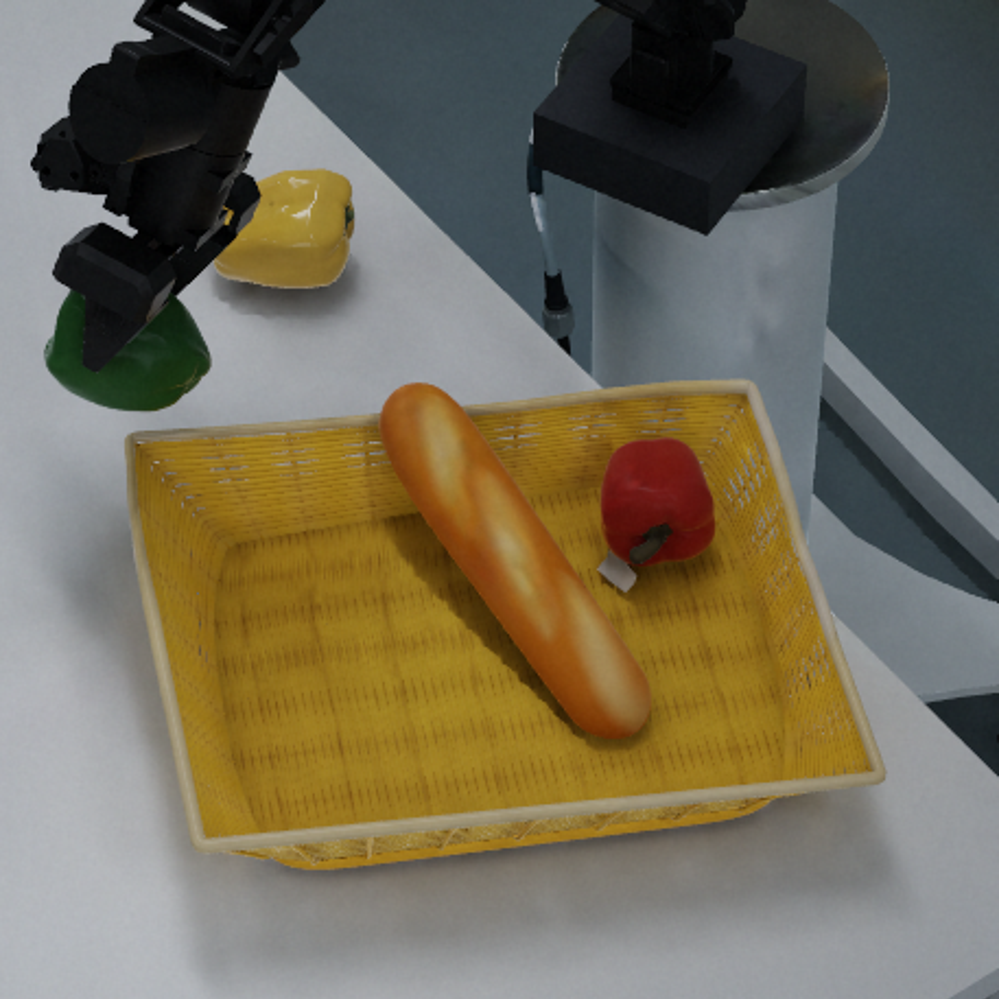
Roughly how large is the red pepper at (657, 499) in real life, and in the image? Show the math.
True span ≈ 7.5 cm
Edge pixels: (657, 439), (657, 563)
Span in pixels = 563 − 439 = 124 px
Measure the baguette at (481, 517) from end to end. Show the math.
True span ≈ 25.9 cm
Edge pixels: (395, 391), (630, 736)
Span in pixels = √((630 − 395)² + (736 − 391)²) = 417 px
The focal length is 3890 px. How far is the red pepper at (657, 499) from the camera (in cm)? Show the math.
Distance = focal length × true span / span in pixels = 3890 × 7.5 / 124 = 235.3 cm
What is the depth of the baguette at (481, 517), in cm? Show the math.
Distance = focal length × true span / span in pixels = 3890 × 25.9 / 417 = 241.6 cm
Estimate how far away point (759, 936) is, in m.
2.216
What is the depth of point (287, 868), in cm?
226.2
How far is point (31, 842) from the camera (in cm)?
228.2
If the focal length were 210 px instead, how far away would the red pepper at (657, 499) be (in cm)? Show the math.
Distance = focal length × true span / span in pixels = 210 × 7.5 / 124 = 12.7 cm
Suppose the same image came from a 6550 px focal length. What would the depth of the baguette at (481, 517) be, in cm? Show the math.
Distance = focal length × true span / span in pixels = 6550 × 25.9 / 417 = 406.8 cm
